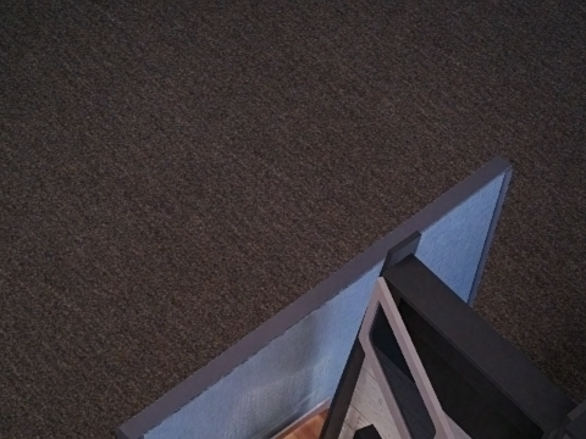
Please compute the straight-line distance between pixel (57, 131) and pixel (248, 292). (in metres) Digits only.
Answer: 0.60
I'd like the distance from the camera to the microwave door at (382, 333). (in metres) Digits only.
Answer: 2.30
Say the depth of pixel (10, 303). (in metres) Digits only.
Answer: 3.39
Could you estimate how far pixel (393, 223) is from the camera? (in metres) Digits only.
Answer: 3.66
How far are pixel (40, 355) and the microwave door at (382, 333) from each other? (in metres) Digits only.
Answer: 1.21
